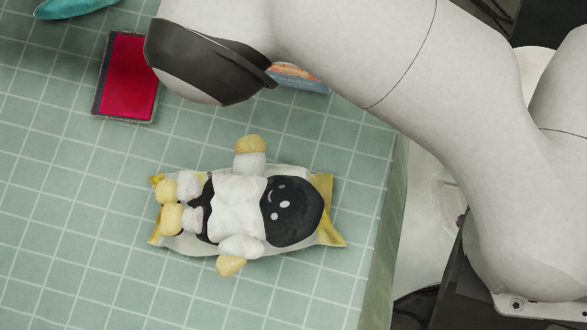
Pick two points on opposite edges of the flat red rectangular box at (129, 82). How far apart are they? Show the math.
Real span ≈ 12.2 cm
Edge pixels: (122, 120), (140, 33)
Span in pixels = sqrt((140 - 122)^2 + (120 - 33)^2) = 89 px
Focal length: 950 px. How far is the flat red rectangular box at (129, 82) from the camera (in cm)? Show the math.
Distance = focal length * real span / span in pixels = 950 * 12.2 / 89 = 130.2 cm
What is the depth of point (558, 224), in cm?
75.4
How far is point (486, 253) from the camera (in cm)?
79.6
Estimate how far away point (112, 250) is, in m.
1.191
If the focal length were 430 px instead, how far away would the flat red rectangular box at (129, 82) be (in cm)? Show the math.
Distance = focal length * real span / span in pixels = 430 * 12.2 / 89 = 58.9 cm
